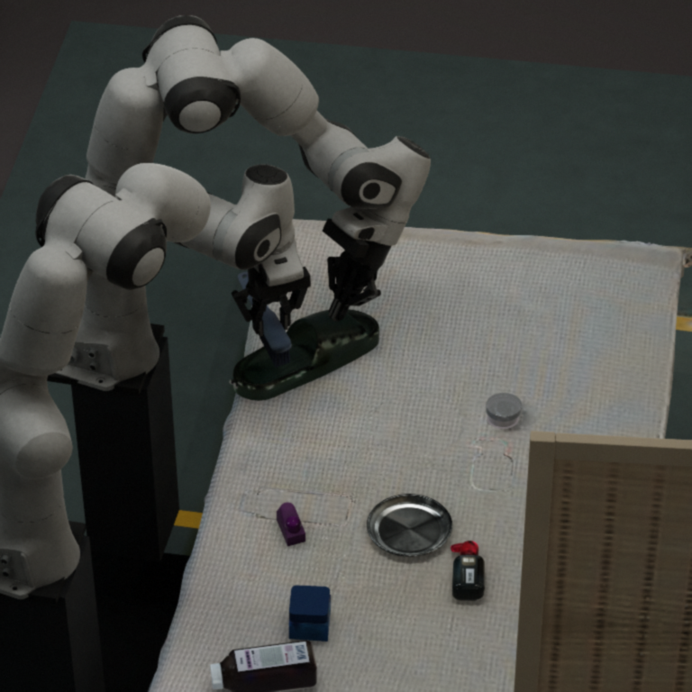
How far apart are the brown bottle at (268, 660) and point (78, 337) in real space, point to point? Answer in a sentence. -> In the real scene, the brown bottle at (268, 660) and point (78, 337) are separated by 0.79 m, point to point.
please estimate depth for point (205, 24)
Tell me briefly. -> Measured from the camera, point (205, 24) is 4.23 m away.
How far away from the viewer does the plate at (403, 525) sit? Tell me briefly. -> The camera depth at the plate at (403, 525) is 4.31 m.
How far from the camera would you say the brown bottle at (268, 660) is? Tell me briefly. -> The brown bottle at (268, 660) sits 4.03 m from the camera.
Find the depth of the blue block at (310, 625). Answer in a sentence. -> Relative to the camera, the blue block at (310, 625) sits at a depth of 4.11 m.
